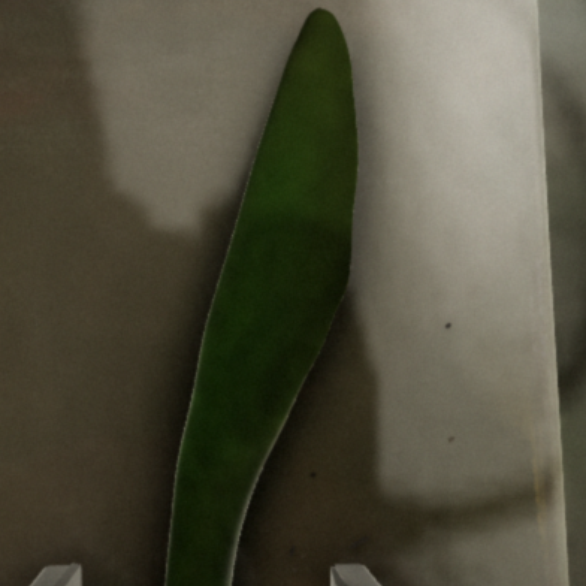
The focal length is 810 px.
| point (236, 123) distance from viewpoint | 6.4 in |
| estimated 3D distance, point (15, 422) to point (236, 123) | 2.9 in |
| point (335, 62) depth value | 6.3 in |
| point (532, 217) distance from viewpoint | 6.6 in |
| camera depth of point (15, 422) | 6.2 in |
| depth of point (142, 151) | 6.4 in |
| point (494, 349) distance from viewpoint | 6.5 in |
